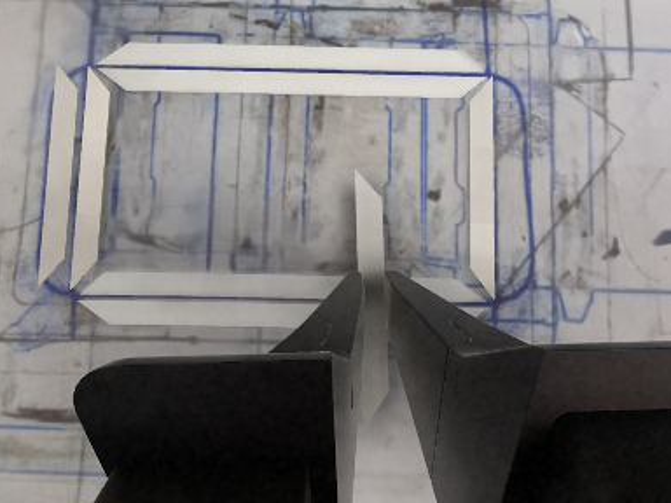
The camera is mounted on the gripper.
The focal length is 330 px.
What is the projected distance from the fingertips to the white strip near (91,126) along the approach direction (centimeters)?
Only counting the approach direction, the white strip near (91,126) is forward of the fingertip plane by 4.3 centimeters.
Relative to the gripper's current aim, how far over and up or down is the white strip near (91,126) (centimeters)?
The planar move that aligns the end effector with the white strip near (91,126) is 10.8 centimeters left and 4.9 centimeters up.
